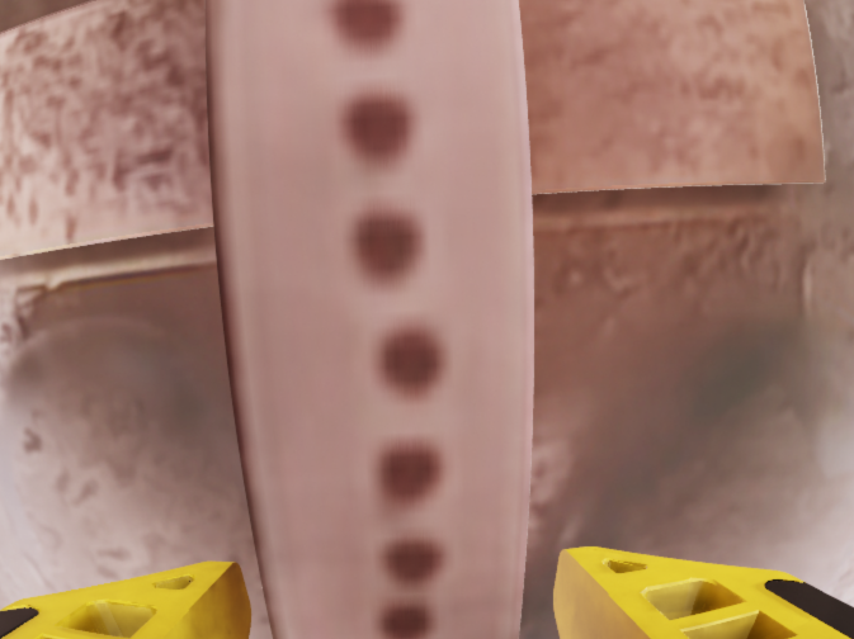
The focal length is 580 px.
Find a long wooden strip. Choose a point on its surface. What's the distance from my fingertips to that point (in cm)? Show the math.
Where the fingertips would meet: pixel (400, 586), depth ~ 8.9 cm
Long wooden strip: pixel (350, 426), depth ~ 5.6 cm
Ahead = object depth - fingertip depth = 5.6 - 8.9 = -3.3 cm
Right of the fingertips ~ -0.6 cm
Down from the fingertips ~ -3.5 cm
Distance = sqrt(ahead**2 + right**2 + down**2) = sqrt((-3.3)**2 + (-0.6)**2 + (-3.5)**2) = 4.8 cm
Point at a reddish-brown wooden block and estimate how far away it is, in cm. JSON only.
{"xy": [6, 123], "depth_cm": 16.5}
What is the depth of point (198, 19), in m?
0.156
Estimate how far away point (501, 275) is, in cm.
5.3
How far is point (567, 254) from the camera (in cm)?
19.4
